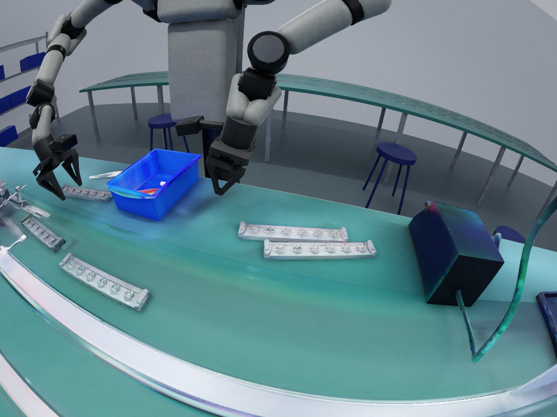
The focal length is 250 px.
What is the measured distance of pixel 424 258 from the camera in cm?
43.1

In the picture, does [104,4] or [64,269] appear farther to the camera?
[104,4]

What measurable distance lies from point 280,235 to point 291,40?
34.7 centimetres

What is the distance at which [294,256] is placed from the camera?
0.445m

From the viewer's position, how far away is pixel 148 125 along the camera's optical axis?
1.845m

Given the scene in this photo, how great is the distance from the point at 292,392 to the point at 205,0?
0.718 m

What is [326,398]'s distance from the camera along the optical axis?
0.255m

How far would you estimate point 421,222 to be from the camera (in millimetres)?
480

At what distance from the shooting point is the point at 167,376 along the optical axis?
0.836 ft

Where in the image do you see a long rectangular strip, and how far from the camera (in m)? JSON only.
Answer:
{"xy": [307, 233], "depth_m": 0.496}

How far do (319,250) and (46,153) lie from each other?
613 millimetres

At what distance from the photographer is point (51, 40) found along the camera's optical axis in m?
0.376

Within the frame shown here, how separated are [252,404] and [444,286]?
0.348 metres

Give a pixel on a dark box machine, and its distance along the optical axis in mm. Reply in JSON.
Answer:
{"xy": [441, 238], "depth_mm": 379}

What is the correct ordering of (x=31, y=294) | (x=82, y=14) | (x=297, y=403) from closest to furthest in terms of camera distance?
(x=297, y=403) < (x=31, y=294) < (x=82, y=14)

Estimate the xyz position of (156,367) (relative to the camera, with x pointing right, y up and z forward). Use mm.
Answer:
(-161, -211, 261)

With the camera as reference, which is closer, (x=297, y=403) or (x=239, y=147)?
(x=297, y=403)

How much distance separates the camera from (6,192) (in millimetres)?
423

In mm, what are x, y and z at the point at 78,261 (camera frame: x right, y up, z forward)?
(-385, -103, 373)

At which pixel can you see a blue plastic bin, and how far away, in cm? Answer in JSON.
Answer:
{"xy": [126, 198], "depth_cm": 48.6}
